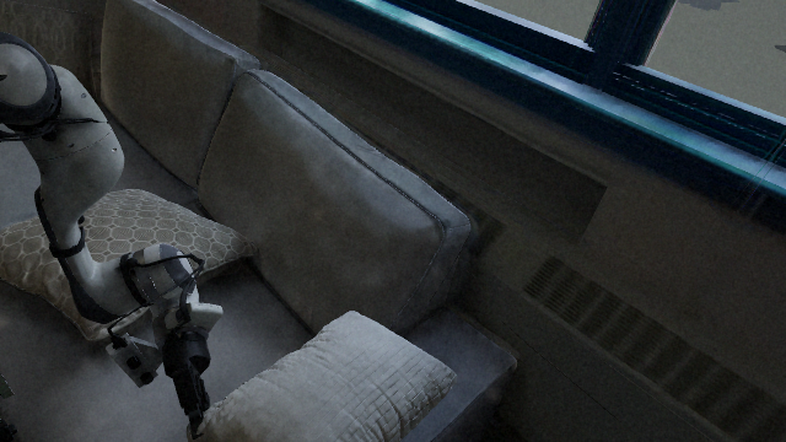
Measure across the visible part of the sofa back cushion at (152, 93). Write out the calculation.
Actual size ~ 50.5 cm
Edge pixels: (130, 135), (192, 21)
Size in the image = sqrt((192 - 130)**2 + (135 - 21)**2) = 130 px
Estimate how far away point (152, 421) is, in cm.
98.4
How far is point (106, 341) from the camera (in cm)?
102.5
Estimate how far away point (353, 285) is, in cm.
117.5
